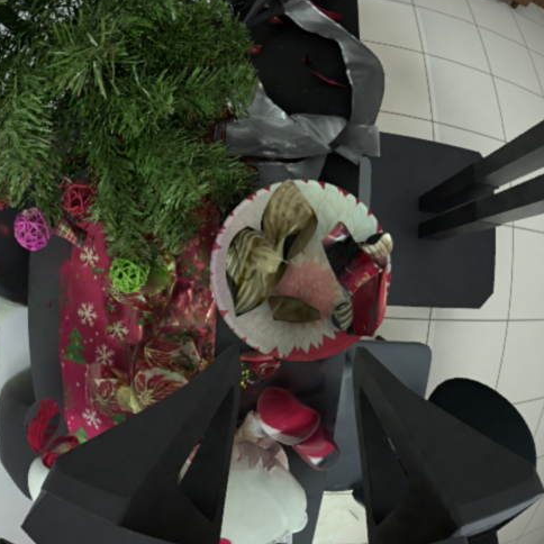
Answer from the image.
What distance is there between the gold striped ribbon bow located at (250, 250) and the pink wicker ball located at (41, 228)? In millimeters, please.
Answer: 224 millimeters
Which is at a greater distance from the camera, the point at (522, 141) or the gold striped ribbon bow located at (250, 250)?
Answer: the point at (522, 141)
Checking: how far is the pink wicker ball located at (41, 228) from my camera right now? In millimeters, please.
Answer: 238 millimeters
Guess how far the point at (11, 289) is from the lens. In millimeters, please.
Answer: 442 millimeters
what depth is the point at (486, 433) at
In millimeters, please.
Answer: 452 millimeters
